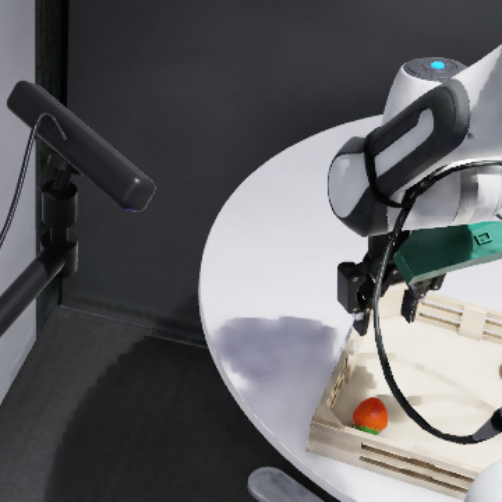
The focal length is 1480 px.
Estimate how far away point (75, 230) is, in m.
3.01
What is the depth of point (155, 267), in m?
3.00
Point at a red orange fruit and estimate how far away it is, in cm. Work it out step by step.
Location: (363, 414)
Opposite edges: (358, 404), (383, 429)
Size in pixels = sqrt((383 - 358)^2 + (429 - 404)^2) = 35 px
True size: about 4.2 cm
Distance from the camera = focal length * true size / size in pixels = 1480 * 4.2 / 35 = 177.6 cm
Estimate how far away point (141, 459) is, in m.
2.81
